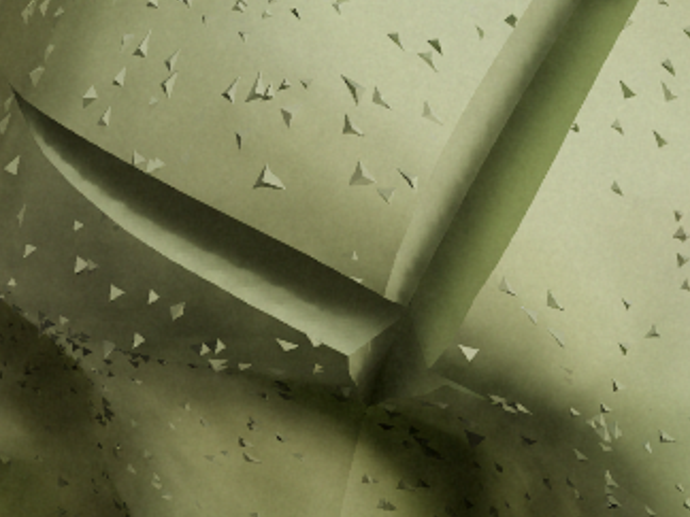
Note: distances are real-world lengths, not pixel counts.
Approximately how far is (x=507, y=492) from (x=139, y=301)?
0.038 metres

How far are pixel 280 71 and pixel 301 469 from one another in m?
0.044

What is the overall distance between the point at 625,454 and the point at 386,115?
0.030m

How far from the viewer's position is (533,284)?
11.3cm

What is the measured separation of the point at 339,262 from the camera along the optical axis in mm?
113

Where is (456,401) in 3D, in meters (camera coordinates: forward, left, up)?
(0.122, -0.008, -0.011)

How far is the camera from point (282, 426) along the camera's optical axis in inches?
5.48

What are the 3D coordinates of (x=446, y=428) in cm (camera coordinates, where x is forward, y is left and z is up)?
(13.4, -0.8, -1.4)

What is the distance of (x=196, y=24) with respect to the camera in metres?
0.112

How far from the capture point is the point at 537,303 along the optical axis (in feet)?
0.373

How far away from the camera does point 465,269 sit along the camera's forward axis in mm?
119

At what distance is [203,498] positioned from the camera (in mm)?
143

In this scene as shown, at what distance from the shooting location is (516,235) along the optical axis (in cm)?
11.2

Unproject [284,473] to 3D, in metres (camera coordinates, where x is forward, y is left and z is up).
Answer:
(0.141, 0.005, -0.018)

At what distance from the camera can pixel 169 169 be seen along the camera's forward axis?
0.113 metres
